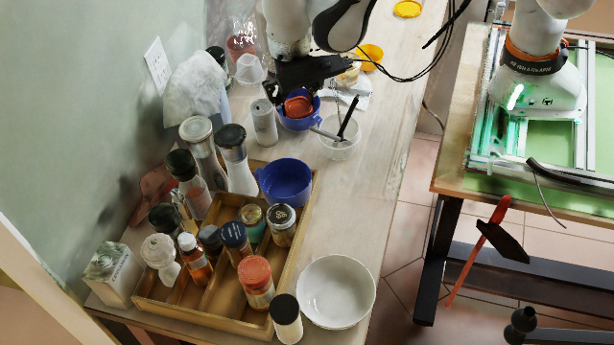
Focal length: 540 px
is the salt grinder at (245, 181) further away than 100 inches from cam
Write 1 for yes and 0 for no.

0

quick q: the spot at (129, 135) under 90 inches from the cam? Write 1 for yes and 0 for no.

1

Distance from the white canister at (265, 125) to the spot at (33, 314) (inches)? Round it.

55 inches

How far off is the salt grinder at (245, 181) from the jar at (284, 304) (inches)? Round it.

12 inches

